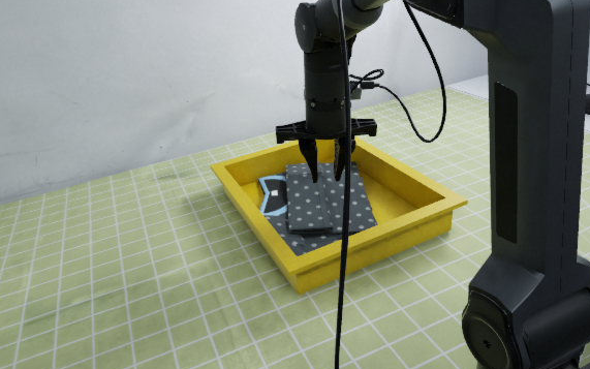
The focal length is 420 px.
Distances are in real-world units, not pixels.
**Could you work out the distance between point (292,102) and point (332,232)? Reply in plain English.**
About 52.6 cm, straight-line.

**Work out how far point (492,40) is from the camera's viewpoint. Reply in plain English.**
Point (492,40) sits about 26.9 cm away.

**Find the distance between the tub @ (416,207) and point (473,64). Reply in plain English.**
Around 82.1 cm.

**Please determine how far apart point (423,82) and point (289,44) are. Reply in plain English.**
~46.6 cm

